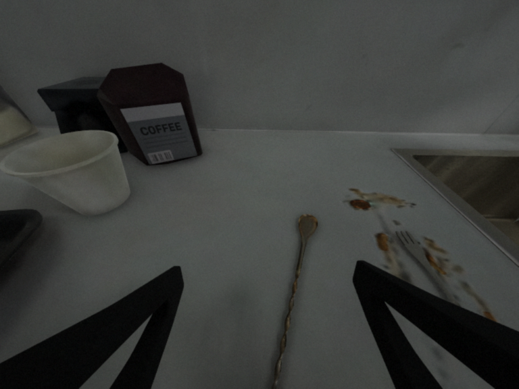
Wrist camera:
fingertip proximity the white cup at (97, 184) or the twisted spoon fork utensil at (311, 226): The twisted spoon fork utensil
pixel (166, 151) left/right of gripper: Left
wrist-cam fingertip alignment to pixel (14, 159): Left by 24.7 centimetres and up by 4.0 centimetres
pixel (463, 214) offset left or right of the jaws: Right by 25.0 centimetres
approach-axis distance from the gripper tips to pixel (463, 214): 12.6 centimetres
